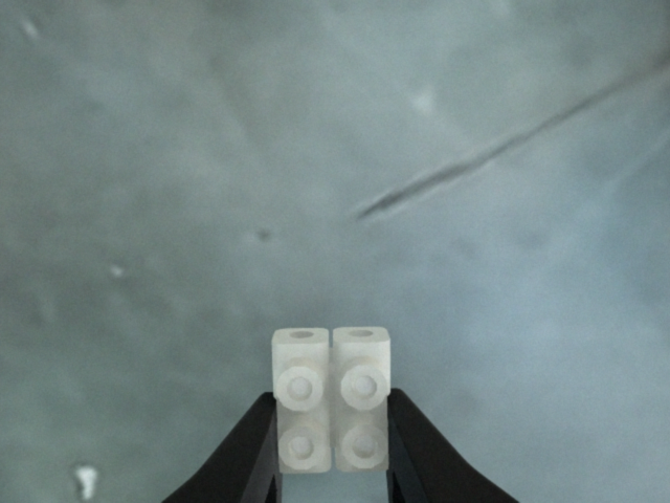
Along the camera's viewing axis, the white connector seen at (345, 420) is 106 millimeters out.
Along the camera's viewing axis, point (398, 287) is 157 millimeters out.
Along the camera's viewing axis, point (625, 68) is 149 millimeters out.
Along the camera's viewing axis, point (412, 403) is 103 millimeters out.
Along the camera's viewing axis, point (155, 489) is 165 millimeters out.
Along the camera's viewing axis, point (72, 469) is 165 millimeters out.
